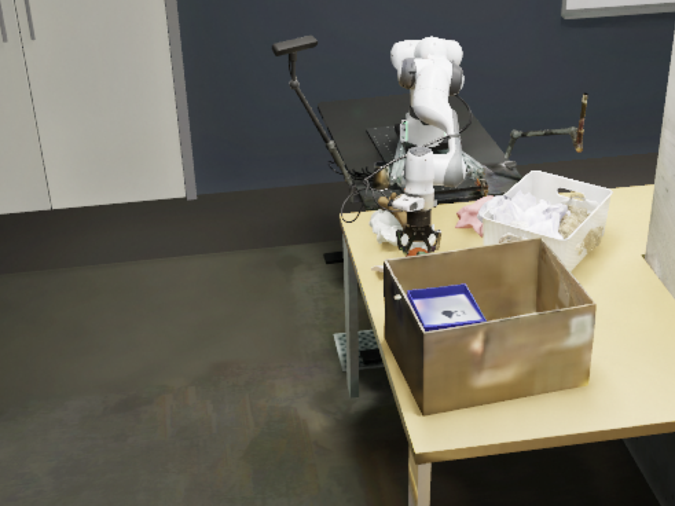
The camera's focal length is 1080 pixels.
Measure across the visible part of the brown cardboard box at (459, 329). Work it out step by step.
Real span ≈ 59.9 cm
Opposite edges: (385, 340), (596, 310)
Apparent span = √((596 - 385)² + (340 - 310)²) = 213 px
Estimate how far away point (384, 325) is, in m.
3.04
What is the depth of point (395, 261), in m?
2.93
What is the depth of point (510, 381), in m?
2.78
